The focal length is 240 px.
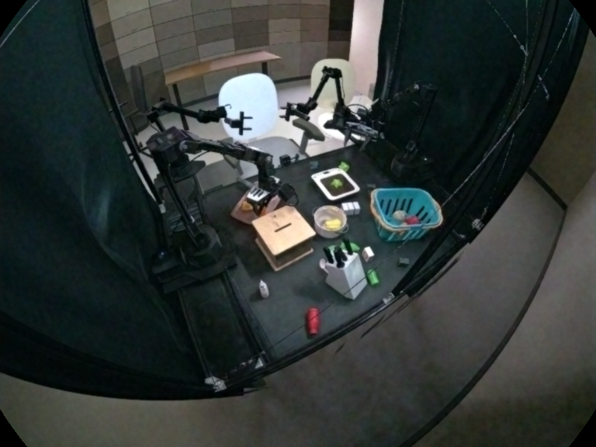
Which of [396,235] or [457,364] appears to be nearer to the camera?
[396,235]

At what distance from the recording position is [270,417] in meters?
1.029

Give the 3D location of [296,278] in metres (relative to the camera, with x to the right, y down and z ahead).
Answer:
(-0.006, 0.176, 0.765)

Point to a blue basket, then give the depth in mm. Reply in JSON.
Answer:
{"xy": [417, 194], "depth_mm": 858}

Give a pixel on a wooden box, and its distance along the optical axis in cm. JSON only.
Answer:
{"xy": [282, 223], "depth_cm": 76.1}

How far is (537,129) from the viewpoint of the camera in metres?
0.473

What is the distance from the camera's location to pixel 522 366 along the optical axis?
27.61 inches

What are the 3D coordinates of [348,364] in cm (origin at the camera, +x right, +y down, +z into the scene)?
(29.2, 82.1, 122.7)

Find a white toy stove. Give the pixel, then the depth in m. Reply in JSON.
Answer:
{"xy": [323, 182], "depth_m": 0.995}

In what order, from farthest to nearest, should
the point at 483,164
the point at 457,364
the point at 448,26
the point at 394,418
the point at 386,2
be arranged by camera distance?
the point at 457,364, the point at 394,418, the point at 386,2, the point at 448,26, the point at 483,164

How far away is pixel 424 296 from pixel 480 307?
0.517 metres

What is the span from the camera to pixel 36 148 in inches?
7.02

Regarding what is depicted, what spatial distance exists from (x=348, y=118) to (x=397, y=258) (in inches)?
34.41

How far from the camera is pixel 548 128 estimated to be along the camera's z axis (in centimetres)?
45.5

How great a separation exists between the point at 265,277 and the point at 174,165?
66.3cm

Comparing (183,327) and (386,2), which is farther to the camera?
(386,2)

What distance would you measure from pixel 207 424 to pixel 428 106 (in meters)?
1.898

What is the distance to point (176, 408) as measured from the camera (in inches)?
39.56

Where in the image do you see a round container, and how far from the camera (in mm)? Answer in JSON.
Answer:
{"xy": [333, 215], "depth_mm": 912}

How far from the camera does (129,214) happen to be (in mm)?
618

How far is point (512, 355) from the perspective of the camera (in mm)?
890
